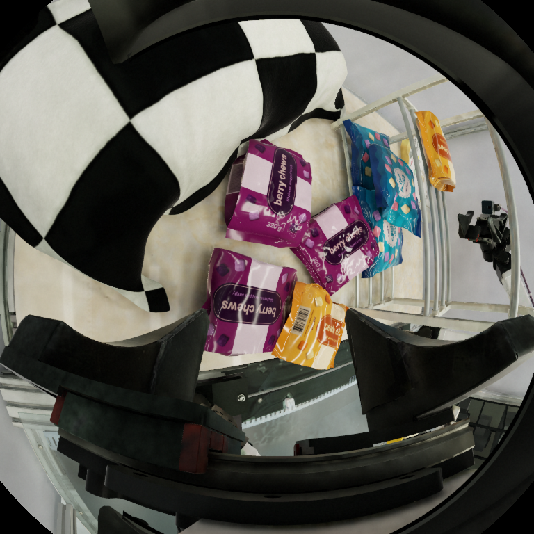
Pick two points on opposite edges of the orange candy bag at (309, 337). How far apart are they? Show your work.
Actual size: about 12.6 cm
Edges: (300, 364), (326, 290)
Size in the image = sqrt((326 - 300)^2 + (364 - 290)^2) = 78 px
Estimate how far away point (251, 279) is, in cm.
30.2
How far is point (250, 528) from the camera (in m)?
0.015
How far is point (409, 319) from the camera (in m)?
0.366
